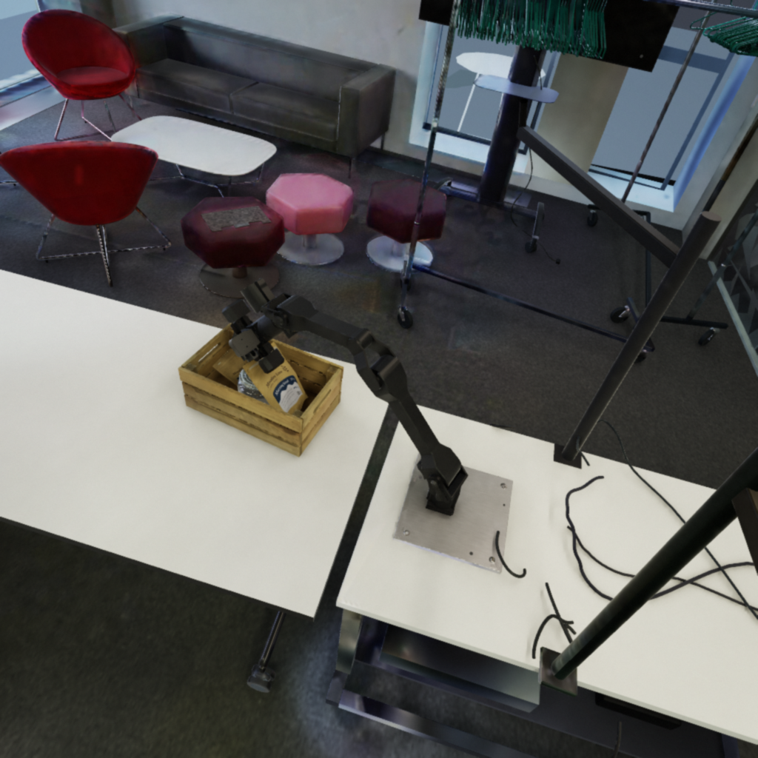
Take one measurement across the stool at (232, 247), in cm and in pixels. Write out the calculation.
Real size ≈ 56.7 cm
Opposite edges: (232, 196), (232, 298)
Apparent size = 298 - 196 = 102 px
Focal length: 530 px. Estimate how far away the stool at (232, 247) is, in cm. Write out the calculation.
Distance = focal length * real size / apparent size = 530 * 56.7 / 102 = 294.6 cm
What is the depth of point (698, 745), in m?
1.553
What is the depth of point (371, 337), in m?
1.099
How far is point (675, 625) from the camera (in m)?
1.120
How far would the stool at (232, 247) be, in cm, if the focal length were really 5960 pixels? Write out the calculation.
Distance = focal length * real size / apparent size = 5960 * 56.7 / 102 = 3313.1 cm
